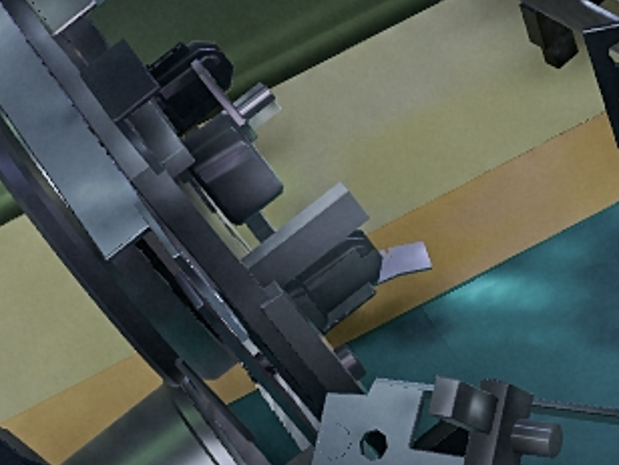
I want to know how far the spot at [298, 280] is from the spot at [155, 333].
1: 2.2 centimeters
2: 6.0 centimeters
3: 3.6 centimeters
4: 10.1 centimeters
3: 3.6 centimeters
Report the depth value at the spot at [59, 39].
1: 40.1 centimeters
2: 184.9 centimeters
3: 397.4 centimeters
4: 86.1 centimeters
1: 40.1 centimeters
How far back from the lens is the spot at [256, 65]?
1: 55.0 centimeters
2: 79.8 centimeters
1: 55.0 centimeters
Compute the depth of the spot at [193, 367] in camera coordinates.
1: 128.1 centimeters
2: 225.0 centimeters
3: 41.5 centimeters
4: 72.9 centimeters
3: 41.5 centimeters
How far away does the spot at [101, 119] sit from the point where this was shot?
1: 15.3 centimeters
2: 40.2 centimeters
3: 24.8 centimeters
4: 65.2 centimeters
2: 40.2 centimeters
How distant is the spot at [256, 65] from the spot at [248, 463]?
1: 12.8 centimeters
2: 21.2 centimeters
1: 12.8 centimeters
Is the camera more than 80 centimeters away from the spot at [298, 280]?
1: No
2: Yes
1: No
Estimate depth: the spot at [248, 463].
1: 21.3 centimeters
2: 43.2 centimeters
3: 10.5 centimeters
2: 43.2 centimeters
